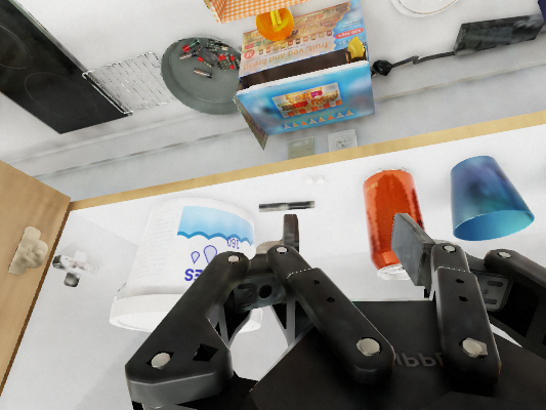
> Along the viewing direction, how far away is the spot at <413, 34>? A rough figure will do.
75 centimeters
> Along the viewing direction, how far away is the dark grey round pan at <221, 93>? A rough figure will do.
93 centimeters
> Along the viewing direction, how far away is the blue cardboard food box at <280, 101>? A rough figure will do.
69 centimeters
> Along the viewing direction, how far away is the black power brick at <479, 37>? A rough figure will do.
72 centimeters
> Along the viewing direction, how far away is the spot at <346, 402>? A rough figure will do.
7 centimeters
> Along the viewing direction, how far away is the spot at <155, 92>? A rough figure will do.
95 centimeters
